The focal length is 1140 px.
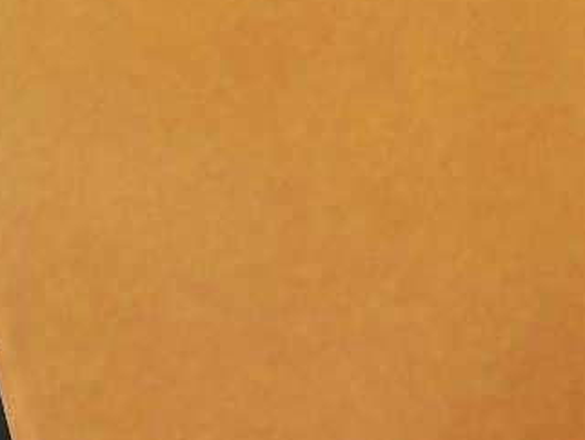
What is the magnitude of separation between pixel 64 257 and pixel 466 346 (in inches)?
2.69

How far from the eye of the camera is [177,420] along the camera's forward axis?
18.4 centimetres

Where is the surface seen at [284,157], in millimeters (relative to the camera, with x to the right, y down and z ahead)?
(-2, -11, 195)

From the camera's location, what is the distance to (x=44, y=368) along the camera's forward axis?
184mm

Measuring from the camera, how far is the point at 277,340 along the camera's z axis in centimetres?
18.8

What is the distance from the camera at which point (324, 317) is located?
189mm

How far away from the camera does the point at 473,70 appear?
20.1 centimetres

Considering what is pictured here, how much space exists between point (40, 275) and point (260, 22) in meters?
0.06

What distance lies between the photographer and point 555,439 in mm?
188

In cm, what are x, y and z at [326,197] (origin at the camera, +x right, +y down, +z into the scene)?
(0.6, -0.4, 19.4)

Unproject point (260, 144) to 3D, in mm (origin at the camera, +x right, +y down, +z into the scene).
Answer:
(-6, -13, 195)

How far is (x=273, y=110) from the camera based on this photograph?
196mm

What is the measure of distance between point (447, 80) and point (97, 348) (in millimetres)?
75

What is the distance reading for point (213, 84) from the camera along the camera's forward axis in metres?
0.20

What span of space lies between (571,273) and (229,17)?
73 mm

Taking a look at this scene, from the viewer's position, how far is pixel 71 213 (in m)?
0.19
